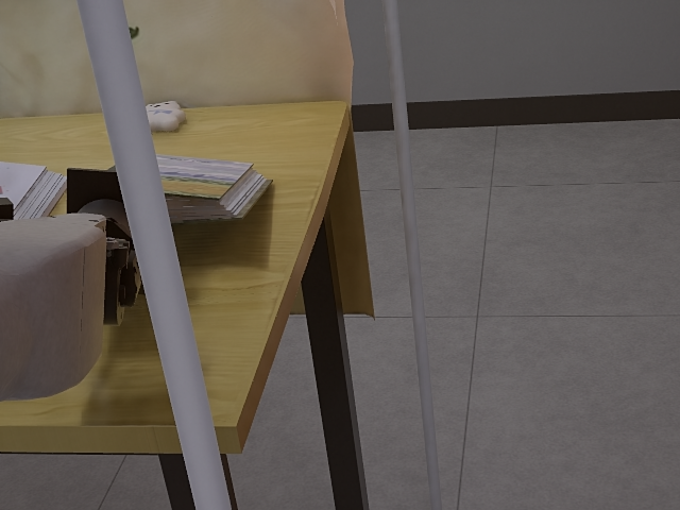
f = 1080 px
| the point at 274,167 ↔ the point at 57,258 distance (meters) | 0.530 |
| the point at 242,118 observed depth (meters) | 1.262 |
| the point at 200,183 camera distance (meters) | 0.975 |
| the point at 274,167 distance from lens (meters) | 1.128 |
